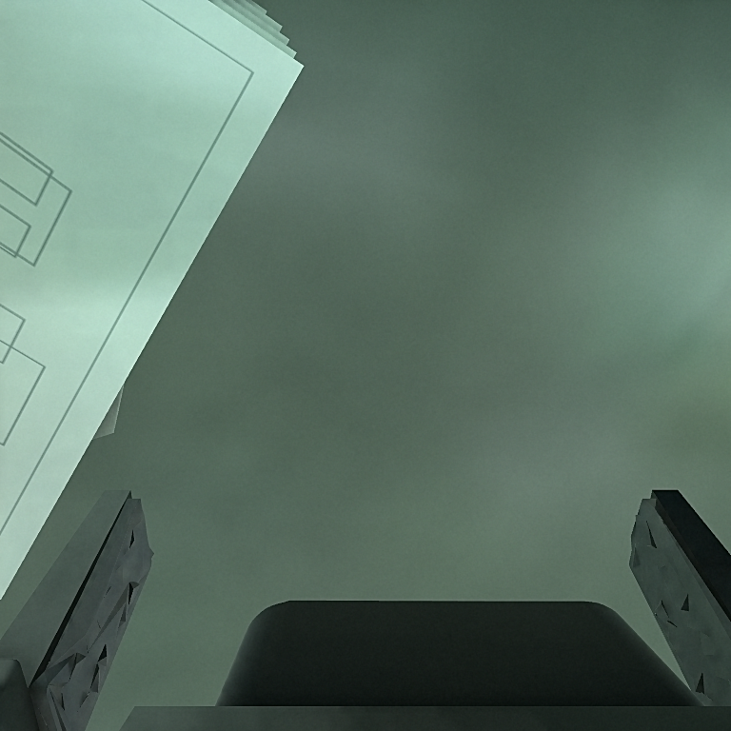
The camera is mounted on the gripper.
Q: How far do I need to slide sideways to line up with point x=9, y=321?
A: left 11.5 centimeters
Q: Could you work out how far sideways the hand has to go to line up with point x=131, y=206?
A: left 7.5 centimeters
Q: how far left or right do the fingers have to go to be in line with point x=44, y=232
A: left 10.0 centimeters
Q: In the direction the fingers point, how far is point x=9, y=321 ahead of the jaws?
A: 10.3 centimeters
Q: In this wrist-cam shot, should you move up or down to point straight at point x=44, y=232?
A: up
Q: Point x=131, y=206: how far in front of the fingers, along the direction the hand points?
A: 11.2 centimeters
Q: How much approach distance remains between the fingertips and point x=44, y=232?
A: 10.6 centimeters
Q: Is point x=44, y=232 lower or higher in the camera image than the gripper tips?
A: higher
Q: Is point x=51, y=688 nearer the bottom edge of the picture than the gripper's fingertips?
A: yes
